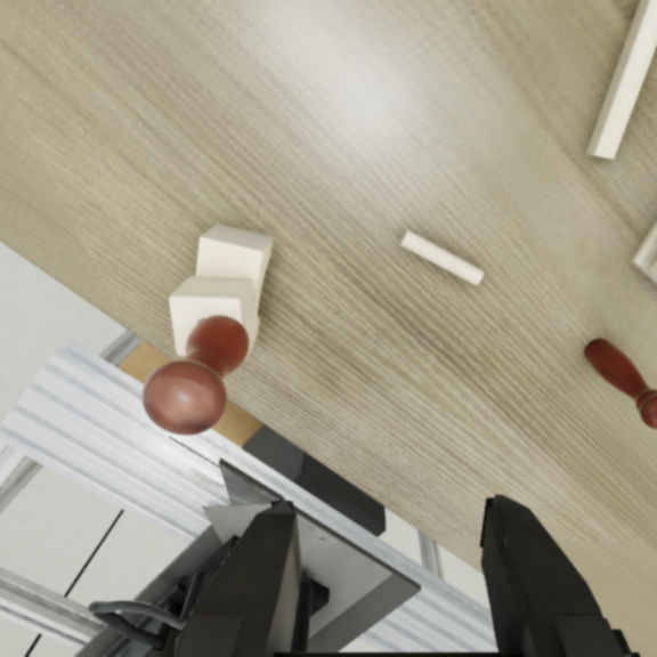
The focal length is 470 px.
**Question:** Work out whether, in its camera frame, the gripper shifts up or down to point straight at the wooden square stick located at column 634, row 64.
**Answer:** Up

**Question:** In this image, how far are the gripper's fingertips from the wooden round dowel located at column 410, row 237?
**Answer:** Approx. 15.0cm

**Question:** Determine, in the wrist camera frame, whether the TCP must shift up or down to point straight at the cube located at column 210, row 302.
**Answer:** Up

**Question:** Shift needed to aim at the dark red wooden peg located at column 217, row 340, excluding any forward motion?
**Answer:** Left by 6.8cm, up by 2.8cm

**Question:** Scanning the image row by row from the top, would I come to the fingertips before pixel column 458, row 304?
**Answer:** No

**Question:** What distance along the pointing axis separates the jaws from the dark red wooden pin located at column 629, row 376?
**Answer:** Approx. 11.4cm

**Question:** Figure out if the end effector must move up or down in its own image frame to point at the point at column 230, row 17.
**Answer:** Up

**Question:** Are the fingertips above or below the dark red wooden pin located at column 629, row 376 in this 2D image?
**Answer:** Below

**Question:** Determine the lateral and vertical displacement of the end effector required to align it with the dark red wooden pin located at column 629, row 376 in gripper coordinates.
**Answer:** Right by 12.6cm, down by 1.3cm

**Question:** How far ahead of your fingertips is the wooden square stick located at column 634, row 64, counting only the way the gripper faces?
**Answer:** Approx. 14.1cm

